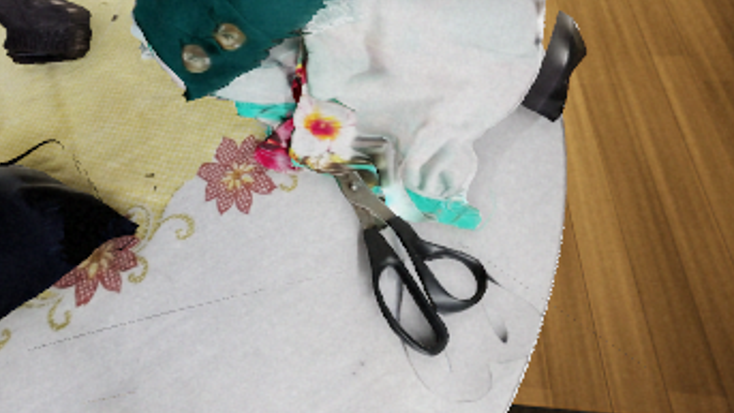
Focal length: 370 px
Input: Do you think the point at <422, 386> or the black curved scrap at pixel <553, 78> is closer to the camera?
(A) the point at <422, 386>
(B) the black curved scrap at pixel <553, 78>
Output: (A)
Input: For this image, determine the depth of the black handled scissors at pixel <377, 221>.
(A) 26.0cm
(B) 95.8cm
(C) 50.0cm
(D) 183.9cm
Output: (A)
Input: the depth at the point at <651, 26>?
(A) 139.2cm
(B) 74.3cm
(C) 260.9cm
(D) 39.6cm
Output: (A)
Input: Relative to the camera, is the point at <324, 219> farther off than the point at <283, 379>?
(A) Yes
(B) No
Output: (A)
Input: So how far away from us is the point at <473, 88> in this picture?
(A) 13.9cm
(B) 26.0cm
Output: (B)
Input: Determine whether the point at <219, 20> is positioned at a distance of less than 50cm from the camera.
(A) Yes
(B) No
Output: (A)
Input: Please give distance of the black curved scrap at pixel <553, 78> from the point at <283, 379>.
(A) 28.1cm
(B) 120.3cm
(C) 74.1cm
(D) 45.6cm
Output: (A)
